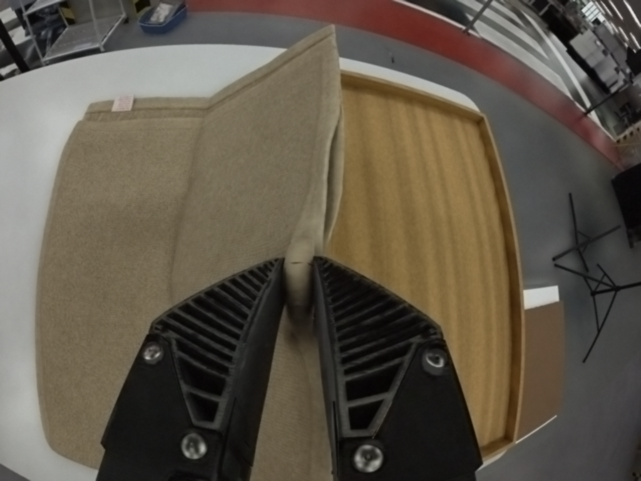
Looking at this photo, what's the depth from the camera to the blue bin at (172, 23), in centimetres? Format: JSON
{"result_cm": 119.5}
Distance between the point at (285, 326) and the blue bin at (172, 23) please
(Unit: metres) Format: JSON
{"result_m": 1.984}
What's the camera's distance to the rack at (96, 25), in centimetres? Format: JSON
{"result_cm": 87.0}
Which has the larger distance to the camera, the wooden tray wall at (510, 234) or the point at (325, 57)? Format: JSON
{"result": "wooden tray wall at (510, 234)"}
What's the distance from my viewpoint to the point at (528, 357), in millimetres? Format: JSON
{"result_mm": 1084}
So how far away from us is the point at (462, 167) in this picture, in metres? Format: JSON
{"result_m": 0.326}
